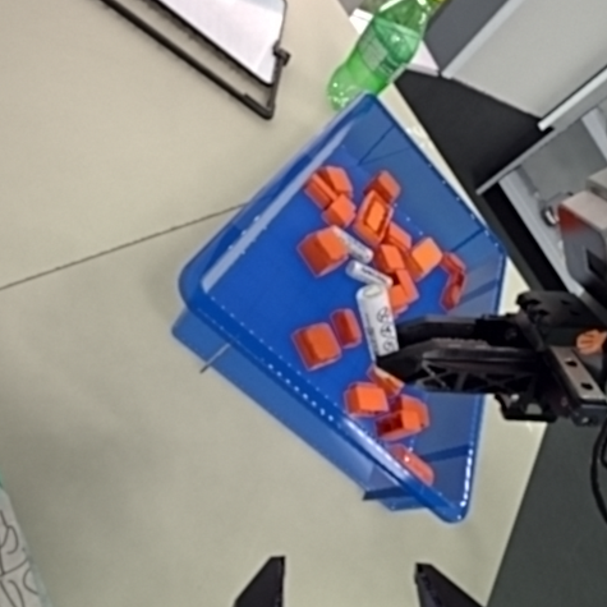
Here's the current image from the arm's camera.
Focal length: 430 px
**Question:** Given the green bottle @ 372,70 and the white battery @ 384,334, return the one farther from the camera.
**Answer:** The green bottle.

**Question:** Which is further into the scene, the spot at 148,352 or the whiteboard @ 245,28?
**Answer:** The whiteboard @ 245,28.

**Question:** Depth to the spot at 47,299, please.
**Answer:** ~25.1 centimetres.

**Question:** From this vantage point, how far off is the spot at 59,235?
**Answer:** ~27.7 centimetres.

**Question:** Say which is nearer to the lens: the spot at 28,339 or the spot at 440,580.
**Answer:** The spot at 440,580.

